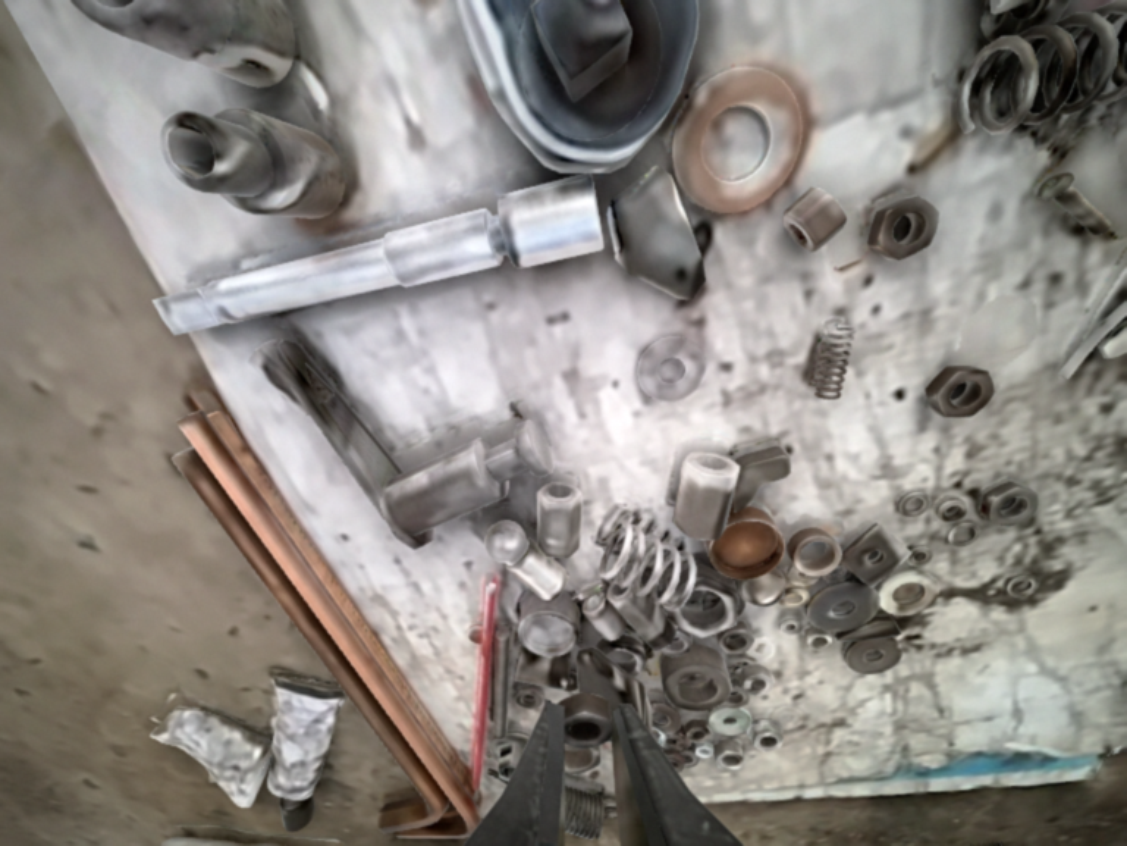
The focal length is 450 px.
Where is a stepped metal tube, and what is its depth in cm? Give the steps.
Pixel: (298, 169)
Edge pixels: (235, 206), (268, 116)
Apparent size = sqrt((268 - 235)^2 + (206 - 116)^2) = 96 px
True size: about 2.1 cm
Depth = focal length * true size / apparent size = 450 * 2.1 / 96 = 9.8 cm
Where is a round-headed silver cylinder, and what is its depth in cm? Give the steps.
Pixel: (521, 557)
Edge pixels: (491, 527), (560, 594)
Apparent size = sqrt((560 - 491)^2 + (594 - 527)^2) = 96 px
True size: about 3.4 cm
Depth = focal length * true size / apparent size = 450 * 3.4 / 96 = 15.9 cm
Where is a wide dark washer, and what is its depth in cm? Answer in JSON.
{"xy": [822, 604], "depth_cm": 16.2}
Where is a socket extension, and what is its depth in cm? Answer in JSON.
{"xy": [561, 204], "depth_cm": 10.3}
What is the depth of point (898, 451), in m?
0.14
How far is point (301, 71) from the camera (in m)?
0.11
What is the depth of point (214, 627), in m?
0.19
